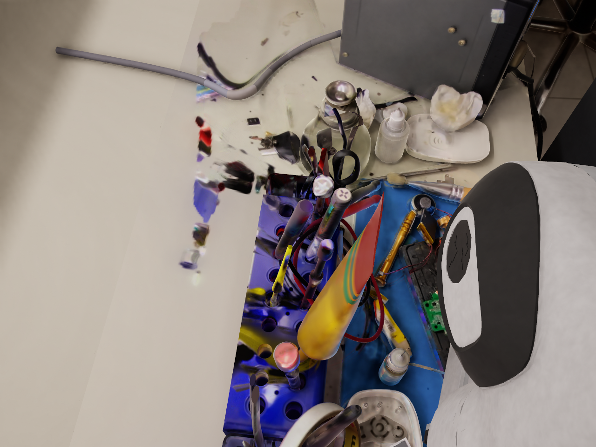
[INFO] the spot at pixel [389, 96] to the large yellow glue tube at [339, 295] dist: 429 mm.
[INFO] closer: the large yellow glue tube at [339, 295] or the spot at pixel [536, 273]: The spot at pixel [536, 273].
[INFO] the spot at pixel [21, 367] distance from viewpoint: 536 mm.
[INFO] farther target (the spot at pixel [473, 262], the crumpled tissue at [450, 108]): The crumpled tissue at [450, 108].
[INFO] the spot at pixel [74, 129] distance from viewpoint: 677 mm.
